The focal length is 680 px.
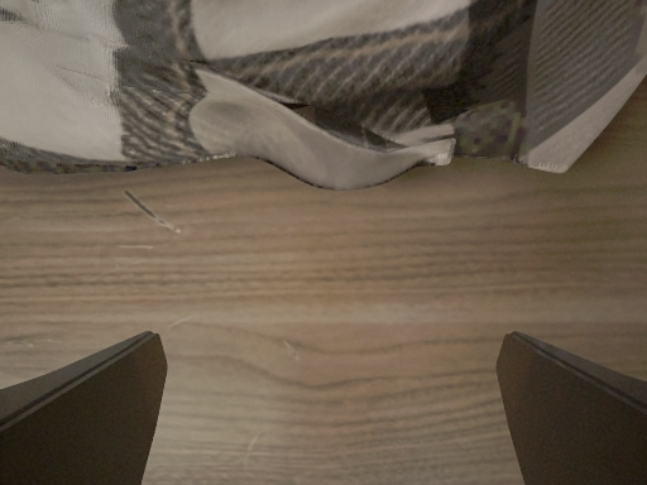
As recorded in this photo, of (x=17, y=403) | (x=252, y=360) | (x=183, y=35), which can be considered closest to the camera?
(x=17, y=403)

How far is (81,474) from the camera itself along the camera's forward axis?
0.305 ft

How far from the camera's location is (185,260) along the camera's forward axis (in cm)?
36.7

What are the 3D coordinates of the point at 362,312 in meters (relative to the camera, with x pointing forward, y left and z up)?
(0.363, -0.021, -0.038)

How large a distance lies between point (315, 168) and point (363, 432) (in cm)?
14.3

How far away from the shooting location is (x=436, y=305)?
1.190 feet

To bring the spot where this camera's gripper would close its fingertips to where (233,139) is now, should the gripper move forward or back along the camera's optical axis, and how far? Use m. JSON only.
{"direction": "forward", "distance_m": 0.210}

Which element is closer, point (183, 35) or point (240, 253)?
point (183, 35)

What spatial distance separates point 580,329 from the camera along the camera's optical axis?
14.18 inches

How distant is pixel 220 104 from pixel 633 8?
210mm

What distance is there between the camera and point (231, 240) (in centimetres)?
36.7

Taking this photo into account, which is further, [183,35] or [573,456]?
[183,35]

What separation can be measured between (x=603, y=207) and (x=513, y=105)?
0.09 m

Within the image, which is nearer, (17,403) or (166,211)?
(17,403)

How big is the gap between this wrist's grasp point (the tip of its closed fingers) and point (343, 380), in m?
0.23

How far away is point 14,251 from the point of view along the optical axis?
0.37 m

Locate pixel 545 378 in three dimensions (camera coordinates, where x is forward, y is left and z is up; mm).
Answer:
(108, -35, -22)

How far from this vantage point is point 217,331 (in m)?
0.36

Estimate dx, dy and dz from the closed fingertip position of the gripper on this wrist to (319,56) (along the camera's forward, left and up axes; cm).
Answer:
(18.3, 0.4, 10.8)

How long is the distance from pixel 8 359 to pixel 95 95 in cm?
15.0

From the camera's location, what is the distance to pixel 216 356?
362mm

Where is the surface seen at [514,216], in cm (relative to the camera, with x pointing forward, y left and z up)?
(36.6, -10.4, 1.4)

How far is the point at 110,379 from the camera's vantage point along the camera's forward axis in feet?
0.34

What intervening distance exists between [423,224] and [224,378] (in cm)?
13.5

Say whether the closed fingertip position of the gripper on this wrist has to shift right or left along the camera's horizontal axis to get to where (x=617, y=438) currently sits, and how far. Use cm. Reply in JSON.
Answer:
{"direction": "right", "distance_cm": 3.5}

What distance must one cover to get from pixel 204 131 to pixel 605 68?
20.0cm

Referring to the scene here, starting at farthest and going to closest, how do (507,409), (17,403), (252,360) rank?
(252,360) → (507,409) → (17,403)
